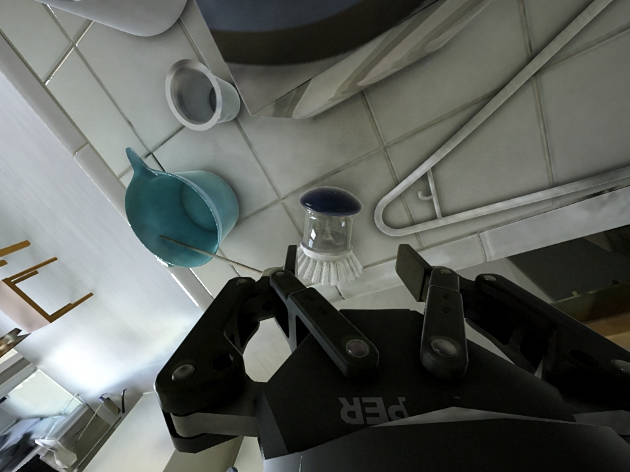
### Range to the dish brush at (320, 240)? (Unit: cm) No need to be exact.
20 cm

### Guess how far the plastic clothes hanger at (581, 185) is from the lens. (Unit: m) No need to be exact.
0.19 m

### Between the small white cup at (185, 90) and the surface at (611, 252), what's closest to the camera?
The small white cup at (185, 90)

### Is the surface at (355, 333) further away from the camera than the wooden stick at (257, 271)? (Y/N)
N

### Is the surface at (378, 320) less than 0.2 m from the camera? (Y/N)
Y

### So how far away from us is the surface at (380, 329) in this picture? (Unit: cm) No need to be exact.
8 cm

